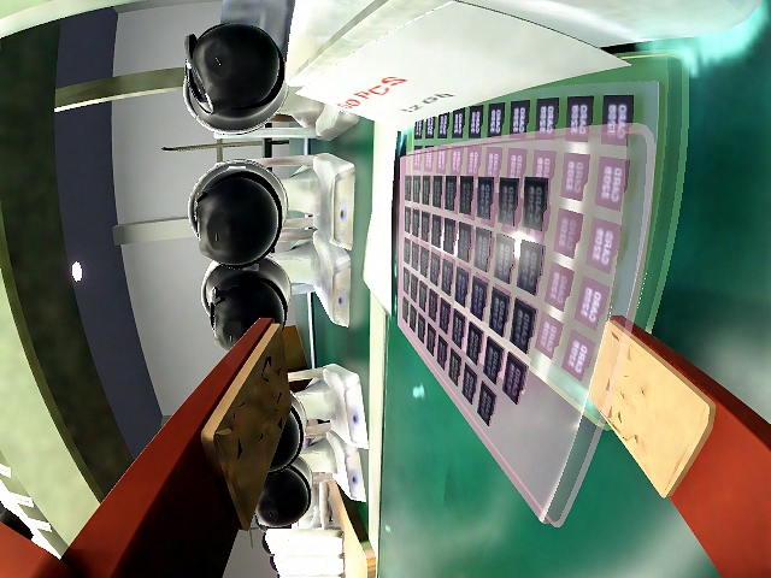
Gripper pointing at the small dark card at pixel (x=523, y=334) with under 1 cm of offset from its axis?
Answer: Nope.
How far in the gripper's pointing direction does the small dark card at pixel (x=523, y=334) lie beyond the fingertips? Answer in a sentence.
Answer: The along-axis distance from the fingertips to the small dark card at pixel (x=523, y=334) works out to 1.8 cm.
